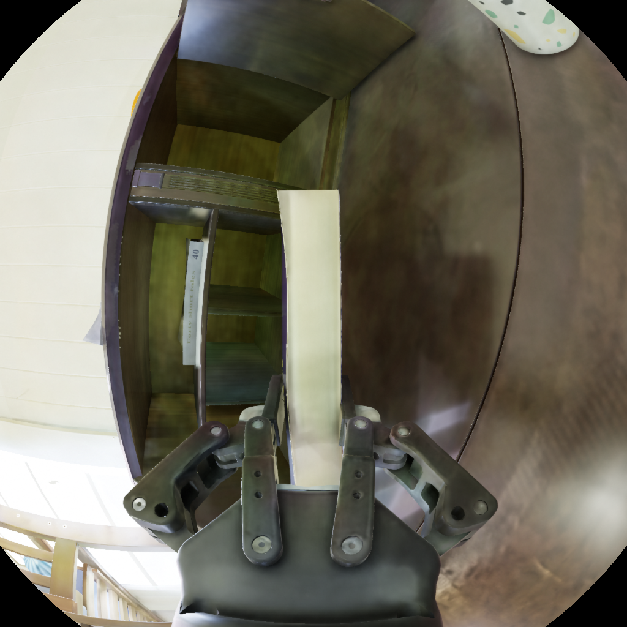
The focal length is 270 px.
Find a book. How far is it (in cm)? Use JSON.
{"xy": [313, 455], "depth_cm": 12.5}
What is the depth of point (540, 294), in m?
0.11
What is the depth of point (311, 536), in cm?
6.3
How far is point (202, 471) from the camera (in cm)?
10.0
